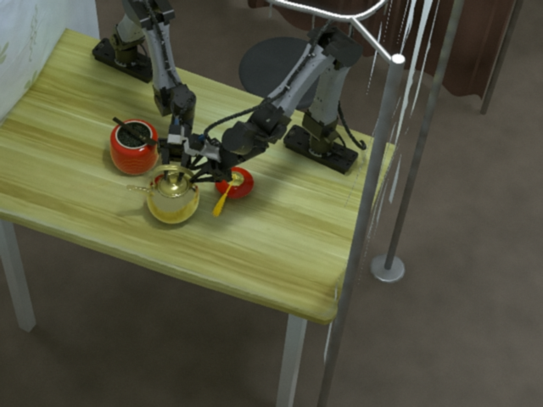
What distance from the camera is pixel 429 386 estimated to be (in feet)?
10.826

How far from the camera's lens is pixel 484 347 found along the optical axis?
339.5cm

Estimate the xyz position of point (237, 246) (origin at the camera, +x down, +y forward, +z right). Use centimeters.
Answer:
(10.8, 267.5, -8.7)

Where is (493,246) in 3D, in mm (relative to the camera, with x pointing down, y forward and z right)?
(147, 3633, 759)

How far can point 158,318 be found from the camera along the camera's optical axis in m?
3.386

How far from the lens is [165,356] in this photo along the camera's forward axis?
3306 millimetres

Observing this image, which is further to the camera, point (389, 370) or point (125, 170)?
point (389, 370)

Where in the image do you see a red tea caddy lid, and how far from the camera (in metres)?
(233, 188), 2.748 metres

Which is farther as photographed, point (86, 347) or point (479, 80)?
point (479, 80)

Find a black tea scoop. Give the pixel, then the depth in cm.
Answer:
[150, 142], 272.7 cm

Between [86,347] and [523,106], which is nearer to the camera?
[86,347]

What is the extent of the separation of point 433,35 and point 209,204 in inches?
58.82

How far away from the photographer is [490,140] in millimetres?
3918

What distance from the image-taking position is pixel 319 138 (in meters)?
2.733

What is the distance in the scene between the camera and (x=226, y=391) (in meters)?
3.248

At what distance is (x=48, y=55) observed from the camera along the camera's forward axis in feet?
9.908

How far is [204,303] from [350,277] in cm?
124.4

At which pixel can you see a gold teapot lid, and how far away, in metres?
[170,184], 2.633 metres

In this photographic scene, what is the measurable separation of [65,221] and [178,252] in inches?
11.84

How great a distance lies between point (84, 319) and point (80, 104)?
30.76 inches
